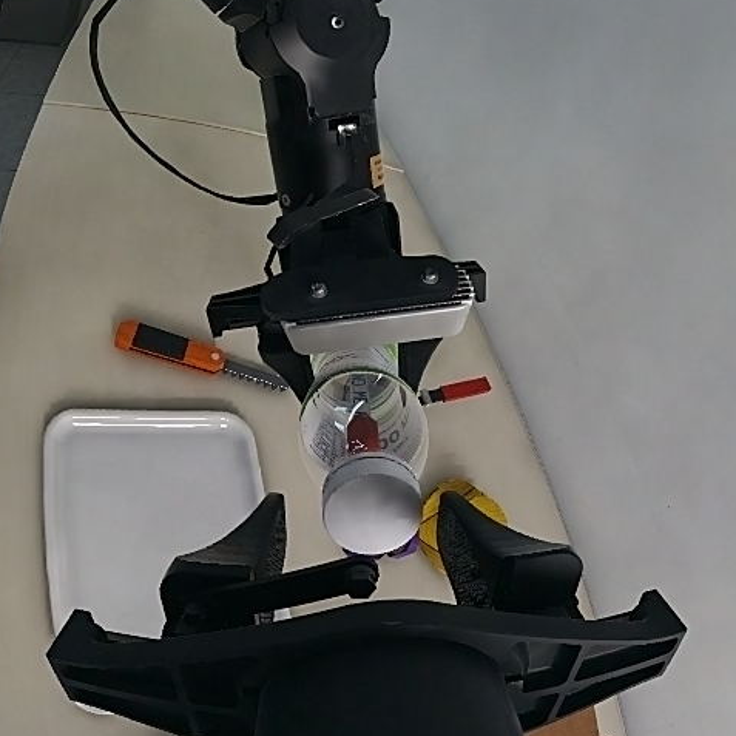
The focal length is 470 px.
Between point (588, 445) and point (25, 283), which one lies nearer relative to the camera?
point (25, 283)

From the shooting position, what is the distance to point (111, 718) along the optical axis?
252 millimetres

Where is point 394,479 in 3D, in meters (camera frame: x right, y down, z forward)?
(0.010, 0.041, 0.172)

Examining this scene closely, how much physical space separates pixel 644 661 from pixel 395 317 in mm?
146

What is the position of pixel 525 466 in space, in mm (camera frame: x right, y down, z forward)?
(223, 140, 632)

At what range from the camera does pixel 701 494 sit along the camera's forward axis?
1.475 ft

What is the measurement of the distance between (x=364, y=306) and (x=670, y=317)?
48.5 cm

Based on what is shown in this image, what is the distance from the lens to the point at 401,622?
0.081 metres

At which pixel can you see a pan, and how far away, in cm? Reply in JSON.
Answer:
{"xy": [477, 389], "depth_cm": 57.4}

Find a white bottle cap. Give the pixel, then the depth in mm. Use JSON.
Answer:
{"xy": [377, 486], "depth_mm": 172}

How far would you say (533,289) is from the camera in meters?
0.669

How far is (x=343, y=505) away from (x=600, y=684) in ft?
0.365

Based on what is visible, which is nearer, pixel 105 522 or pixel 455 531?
pixel 455 531

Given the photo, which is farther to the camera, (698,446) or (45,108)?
(45,108)

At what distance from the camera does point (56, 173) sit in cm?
48.0

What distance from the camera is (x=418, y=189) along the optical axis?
880 millimetres

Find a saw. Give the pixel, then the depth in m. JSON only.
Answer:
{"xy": [168, 354], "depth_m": 0.428}

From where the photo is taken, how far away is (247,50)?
0.633 feet

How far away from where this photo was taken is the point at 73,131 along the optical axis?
1.737ft

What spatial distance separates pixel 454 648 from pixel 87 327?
454 millimetres
